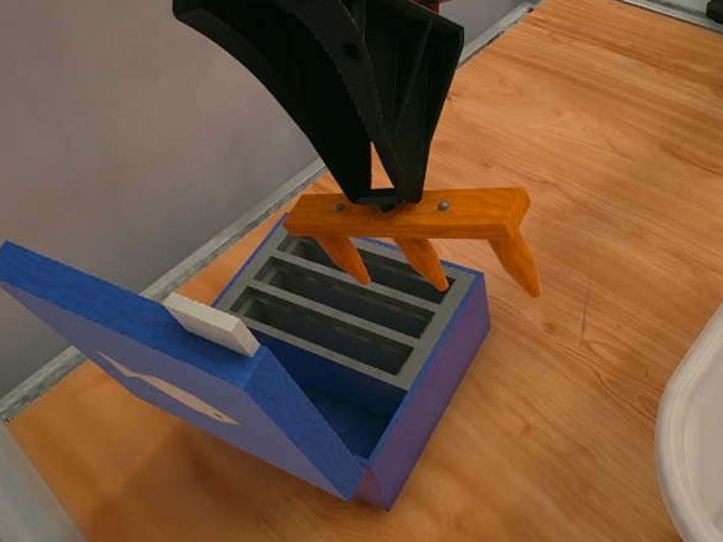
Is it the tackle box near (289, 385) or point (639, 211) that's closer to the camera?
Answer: The tackle box near (289, 385).
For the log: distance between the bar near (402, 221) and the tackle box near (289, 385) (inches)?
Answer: Around 3.5 in.
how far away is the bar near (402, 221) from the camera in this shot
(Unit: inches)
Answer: Around 13.7 in.
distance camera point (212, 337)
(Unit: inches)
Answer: Around 12.6 in.
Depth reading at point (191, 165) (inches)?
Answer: Around 27.0 in.
